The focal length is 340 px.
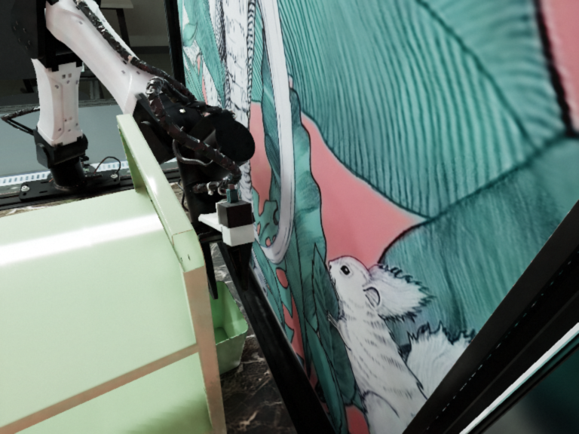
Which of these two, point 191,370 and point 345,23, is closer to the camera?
point 345,23

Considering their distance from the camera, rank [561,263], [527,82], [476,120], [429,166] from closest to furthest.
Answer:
[561,263] < [527,82] < [476,120] < [429,166]

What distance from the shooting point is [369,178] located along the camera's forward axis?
283mm

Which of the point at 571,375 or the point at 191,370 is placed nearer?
the point at 571,375

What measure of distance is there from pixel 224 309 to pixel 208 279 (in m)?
0.096

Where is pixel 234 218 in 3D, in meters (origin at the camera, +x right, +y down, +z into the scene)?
(-0.060, 0.001, 0.374)

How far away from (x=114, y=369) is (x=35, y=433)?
185 millimetres

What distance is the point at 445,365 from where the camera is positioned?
257mm

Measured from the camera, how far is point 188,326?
9.20 inches

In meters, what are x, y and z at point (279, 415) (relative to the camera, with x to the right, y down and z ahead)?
(-0.013, 0.261, 0.447)

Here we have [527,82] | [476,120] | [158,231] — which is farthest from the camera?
[158,231]

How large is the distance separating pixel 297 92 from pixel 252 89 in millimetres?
135

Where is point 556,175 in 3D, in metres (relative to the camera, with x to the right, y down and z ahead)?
(0.127, -0.020, 0.162)

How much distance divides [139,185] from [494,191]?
0.316 meters

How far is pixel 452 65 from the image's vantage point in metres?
0.194

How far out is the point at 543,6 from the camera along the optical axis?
150 millimetres

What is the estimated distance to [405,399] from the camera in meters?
0.313

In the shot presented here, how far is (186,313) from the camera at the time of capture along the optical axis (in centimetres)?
24.1

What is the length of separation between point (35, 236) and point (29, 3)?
358 mm

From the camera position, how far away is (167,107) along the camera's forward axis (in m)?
0.457

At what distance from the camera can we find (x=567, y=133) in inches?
6.07

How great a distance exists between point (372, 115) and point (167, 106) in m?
0.309

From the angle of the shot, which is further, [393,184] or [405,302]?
[405,302]
